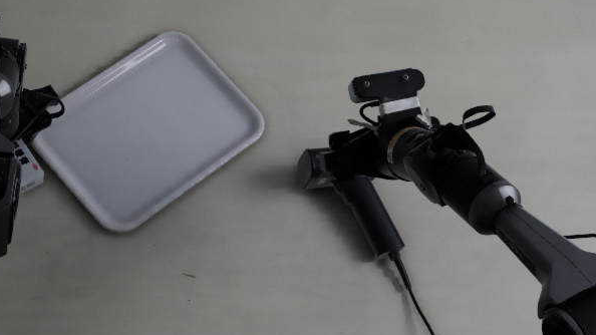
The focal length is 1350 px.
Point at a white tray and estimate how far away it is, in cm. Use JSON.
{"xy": [142, 163], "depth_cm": 169.7}
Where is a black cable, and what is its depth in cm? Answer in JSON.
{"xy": [408, 285], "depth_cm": 167.1}
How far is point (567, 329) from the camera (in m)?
1.163
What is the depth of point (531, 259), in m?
1.229
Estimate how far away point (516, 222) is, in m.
1.261
